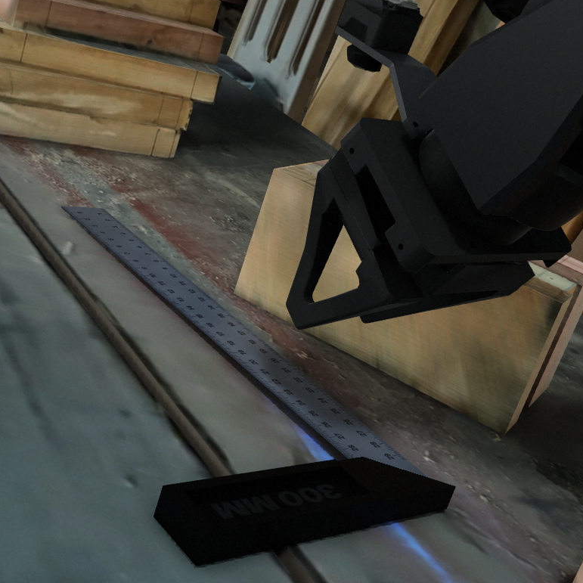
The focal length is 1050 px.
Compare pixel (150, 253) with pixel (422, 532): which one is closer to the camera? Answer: Pixel (422, 532)
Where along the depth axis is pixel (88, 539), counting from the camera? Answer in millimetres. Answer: Around 370 millimetres
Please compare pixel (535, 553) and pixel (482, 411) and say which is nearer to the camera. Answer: Pixel (535, 553)
